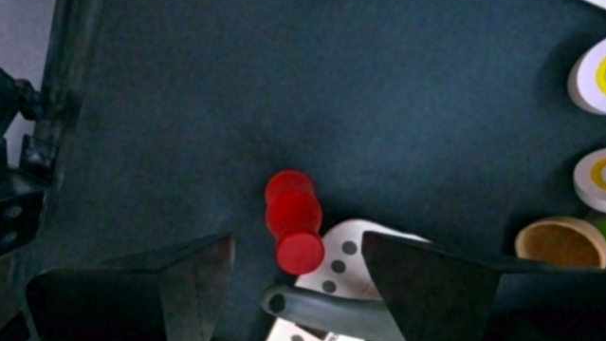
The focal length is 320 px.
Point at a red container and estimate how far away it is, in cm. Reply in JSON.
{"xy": [299, 241], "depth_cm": 13.1}
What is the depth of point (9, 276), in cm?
22.5
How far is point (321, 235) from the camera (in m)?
0.201
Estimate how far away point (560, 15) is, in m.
0.167
